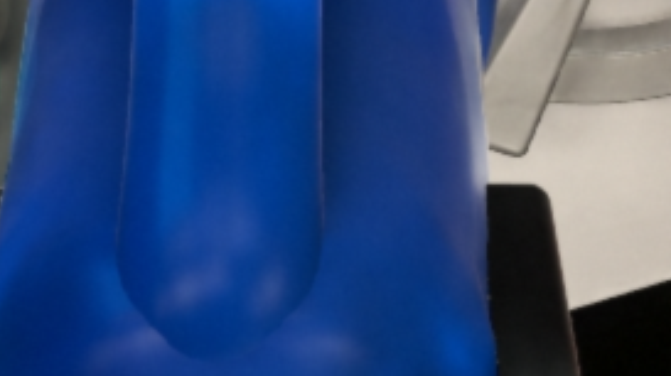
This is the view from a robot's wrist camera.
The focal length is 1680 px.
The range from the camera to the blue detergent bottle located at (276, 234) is 116 millimetres.
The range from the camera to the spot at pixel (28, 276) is 122 millimetres.
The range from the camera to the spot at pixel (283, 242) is 116 millimetres.
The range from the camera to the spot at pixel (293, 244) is 117 millimetres.
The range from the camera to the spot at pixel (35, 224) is 125 millimetres.
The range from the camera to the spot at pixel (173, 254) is 115 millimetres.
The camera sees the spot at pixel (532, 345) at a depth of 131 millimetres.
